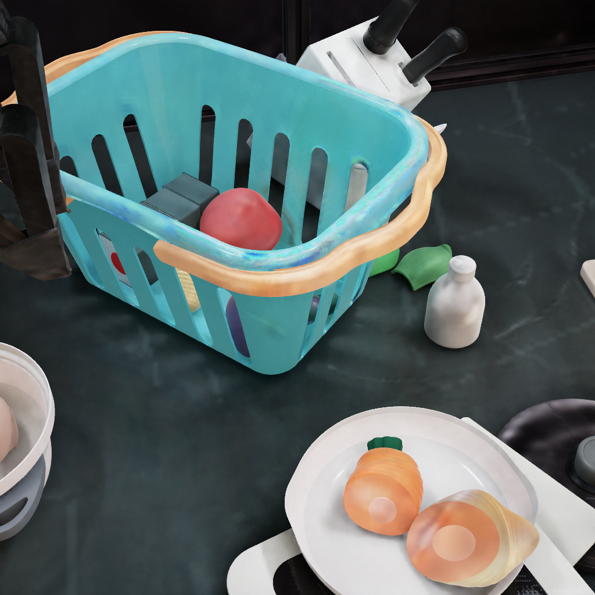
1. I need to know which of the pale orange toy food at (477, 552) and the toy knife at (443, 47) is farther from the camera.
I'd go with the toy knife.
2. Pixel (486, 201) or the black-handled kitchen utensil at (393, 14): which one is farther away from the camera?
Pixel (486, 201) lies farther out.
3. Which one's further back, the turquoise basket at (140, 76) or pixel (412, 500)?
My answer is the turquoise basket at (140, 76).
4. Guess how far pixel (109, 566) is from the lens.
About 45.8 centimetres from the camera.
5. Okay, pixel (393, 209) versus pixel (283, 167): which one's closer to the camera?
It looks like pixel (393, 209) is nearer.
